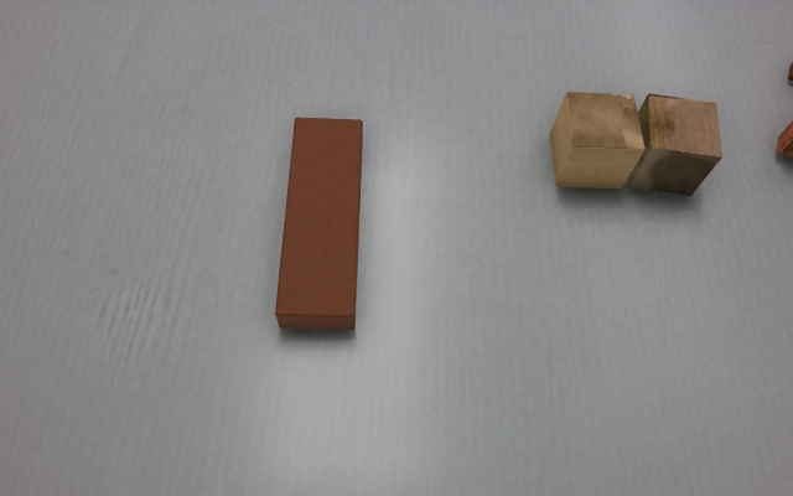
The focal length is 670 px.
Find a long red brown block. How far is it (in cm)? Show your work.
Pixel: (332, 292)
Edge pixels: (283, 222), (359, 225)
Apparent size = sqrt((359 - 283)^2 + (225 - 222)^2) = 76 px
Physical size: about 2.9 cm
Depth = focal length * physical size / apparent size = 670 * 2.9 / 76 = 25.6 cm
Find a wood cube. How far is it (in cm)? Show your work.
Pixel: (585, 139)
Edge pixels: (597, 93), (597, 188)
Apparent size = 188 - 93 = 95 px
Physical size: about 4.0 cm
Depth = focal length * physical size / apparent size = 670 * 4.0 / 95 = 28.2 cm
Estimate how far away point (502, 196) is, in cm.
28.6
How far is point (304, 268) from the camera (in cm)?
24.9
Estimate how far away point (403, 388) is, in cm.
24.5
